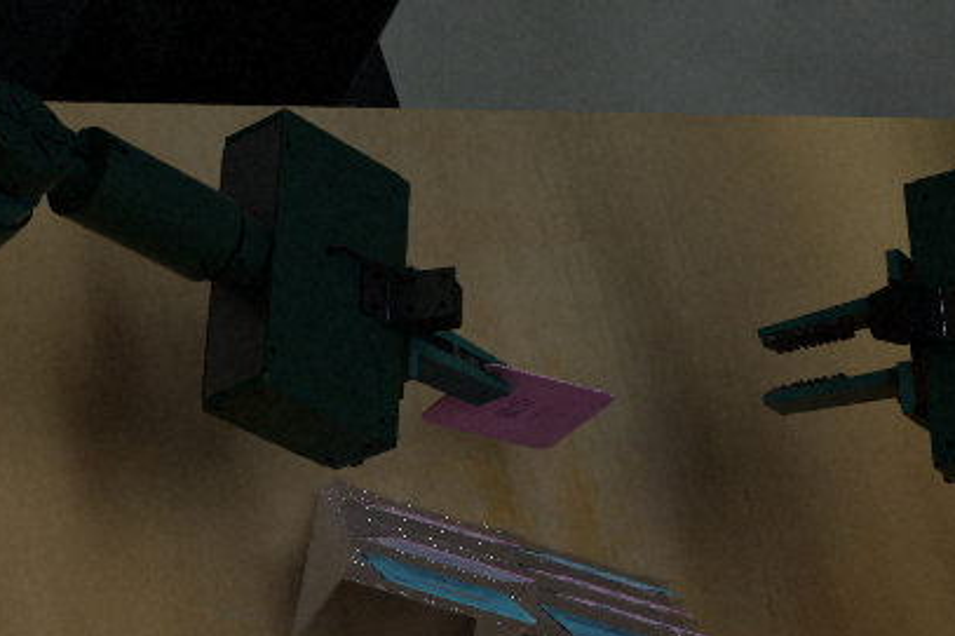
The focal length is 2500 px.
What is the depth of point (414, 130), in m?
1.506
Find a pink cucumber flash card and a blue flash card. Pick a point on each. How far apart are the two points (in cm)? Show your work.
Pink cucumber flash card: at (550, 404), depth ≈ 132.9 cm
Blue flash card: at (489, 599), depth ≈ 124.0 cm
Gap across the image ≈ 10.3 cm
Depth gap = 132.9 - 124.0 = 8.9 cm
Distance = sqrt(gap across the image^2 + depth gap^2) = sqrt(10.3^2 + 8.9^2) = 13.6 cm
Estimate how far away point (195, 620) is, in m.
1.297
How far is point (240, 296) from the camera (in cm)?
117.6
